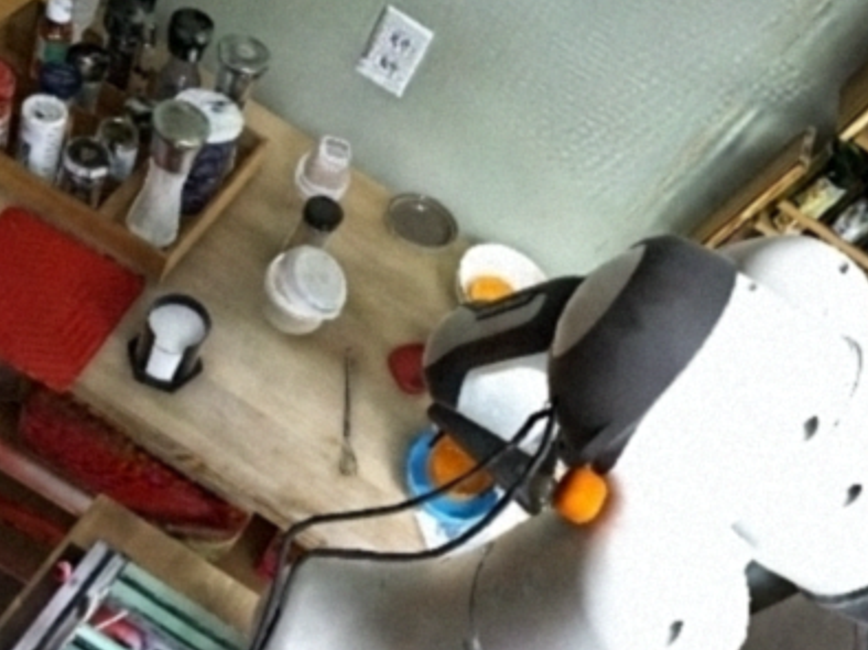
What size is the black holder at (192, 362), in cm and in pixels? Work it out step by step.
Physical size ≈ 11.1 cm
Edges: (158, 389), (178, 293)
Apparent size = √((178 - 158)² + (389 - 293)²) = 98 px
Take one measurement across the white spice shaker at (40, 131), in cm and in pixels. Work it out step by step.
Physical size ≈ 9.1 cm
Edges: (33, 171), (48, 94)
Apparent size = √((48 - 33)² + (171 - 94)²) = 78 px
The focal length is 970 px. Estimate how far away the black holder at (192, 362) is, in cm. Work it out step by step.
Distance from the camera = focal length × physical size / apparent size = 970 × 11.1 / 98 = 109.9 cm
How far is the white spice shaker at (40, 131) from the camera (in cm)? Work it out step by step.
Distance from the camera = focal length × physical size / apparent size = 970 × 9.1 / 78 = 113.2 cm
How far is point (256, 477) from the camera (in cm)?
106.7
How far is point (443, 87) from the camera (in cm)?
126.1
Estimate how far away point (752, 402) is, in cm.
40.1
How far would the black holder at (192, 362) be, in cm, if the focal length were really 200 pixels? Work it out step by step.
Distance from the camera = focal length × physical size / apparent size = 200 × 11.1 / 98 = 22.7 cm
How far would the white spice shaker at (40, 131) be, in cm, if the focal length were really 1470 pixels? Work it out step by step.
Distance from the camera = focal length × physical size / apparent size = 1470 × 9.1 / 78 = 171.5 cm
